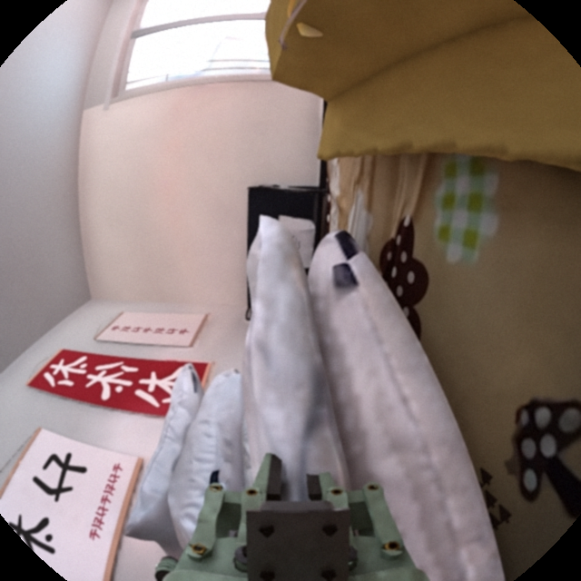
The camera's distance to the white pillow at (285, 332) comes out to 240 millimetres.
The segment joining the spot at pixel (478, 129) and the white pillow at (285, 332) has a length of 240 millimetres.
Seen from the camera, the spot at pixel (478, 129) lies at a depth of 116 millimetres.
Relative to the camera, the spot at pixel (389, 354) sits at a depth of 211 millimetres.
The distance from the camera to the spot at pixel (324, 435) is 154 millimetres.
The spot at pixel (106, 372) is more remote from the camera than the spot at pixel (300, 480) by 1238 millimetres.
